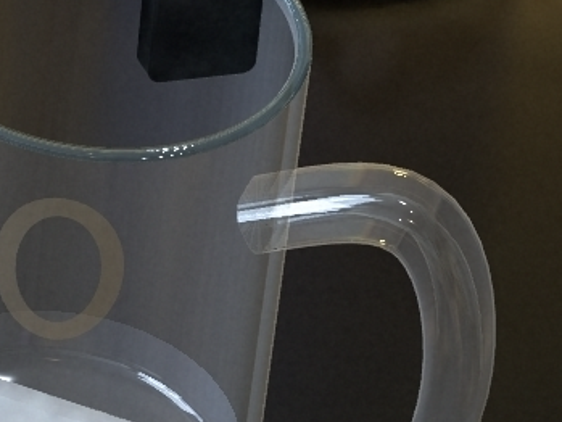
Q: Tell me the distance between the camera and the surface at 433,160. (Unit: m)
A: About 1.22 m.
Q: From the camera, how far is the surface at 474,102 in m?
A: About 1.24 m.
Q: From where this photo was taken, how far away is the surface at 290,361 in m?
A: About 1.16 m.
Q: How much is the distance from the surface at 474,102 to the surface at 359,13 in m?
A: About 0.04 m.
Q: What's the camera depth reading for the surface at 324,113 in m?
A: About 1.23 m.
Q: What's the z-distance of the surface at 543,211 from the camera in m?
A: About 1.21 m.
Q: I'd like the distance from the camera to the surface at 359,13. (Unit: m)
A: About 1.27 m.
